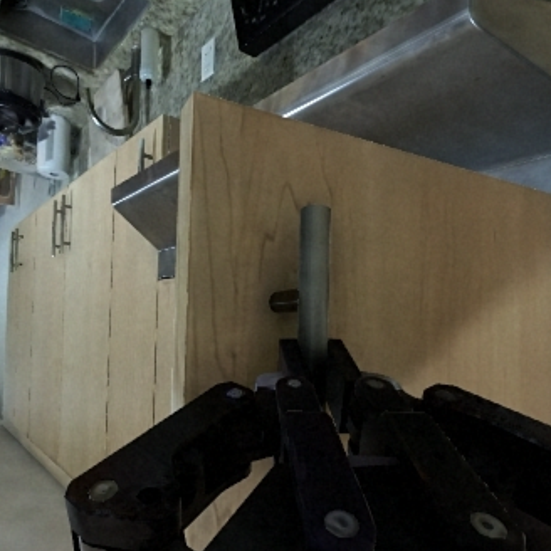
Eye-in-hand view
Q1. closest to cam between the pressure cooker at x=17, y=96 and the spot at x=215, y=130? Use a full sentence.
A1. Comparing the pressure cooker at x=17, y=96 with the spot at x=215, y=130, the nearer to the camera is the spot at x=215, y=130.

Q2. Is the spot at x=343, y=321 or is the spot at x=484, y=249 the farther one from the camera? Use a full sentence.
A2. When the spot at x=343, y=321 and the spot at x=484, y=249 are compared by camera distance, the farther is the spot at x=484, y=249.

Q3. What distance is the spot at x=249, y=383 from the camera at? Report lengths in inches. Use a full sentence.
A3. Looking through the camera, the spot at x=249, y=383 is about 6.9 in away.

Q4. how far away is the pressure cooker at x=17, y=96 from the spot at x=343, y=321
Report lengths in inches. Use a full sentence.
A4. The Euclidean distance from the spot at x=343, y=321 to the pressure cooker at x=17, y=96 measures 74.0 in.

Q5. Tell me the distance between the camera and the spot at x=145, y=375. Report lengths in inches. Use a full sentence.
A5. The spot at x=145, y=375 appears at a camera distance of 35.0 in.

Q6. The spot at x=39, y=81 is how far from the camera? Report lengths in inches. Use a full sentence.
A6. From the look of it, the spot at x=39, y=81 is 65.5 in from the camera.

Q7. What's the camera's distance to the spot at x=12, y=57? Report lengths in inches. Use a full sentence.
A7. The z-distance from the camera to the spot at x=12, y=57 is 61.8 in.

